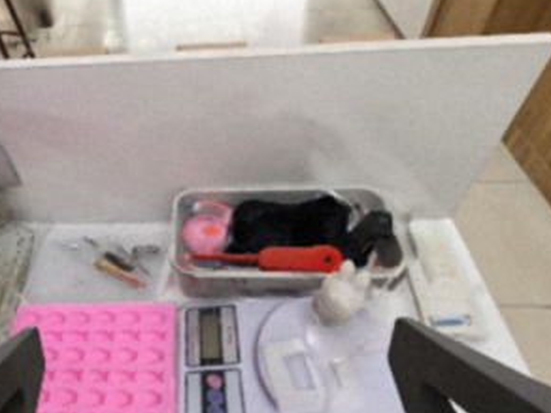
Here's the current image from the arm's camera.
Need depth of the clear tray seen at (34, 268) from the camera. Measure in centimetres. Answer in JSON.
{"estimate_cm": 49.8}

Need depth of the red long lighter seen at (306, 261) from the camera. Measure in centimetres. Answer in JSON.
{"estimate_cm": 49.3}

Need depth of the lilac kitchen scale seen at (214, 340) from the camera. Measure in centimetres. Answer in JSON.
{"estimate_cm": 46.2}

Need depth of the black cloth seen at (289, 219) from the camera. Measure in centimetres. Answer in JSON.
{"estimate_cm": 52.6}

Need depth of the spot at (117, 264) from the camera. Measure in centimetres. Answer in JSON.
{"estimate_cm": 50.9}

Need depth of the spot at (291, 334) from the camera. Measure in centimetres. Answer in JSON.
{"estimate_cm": 46.5}

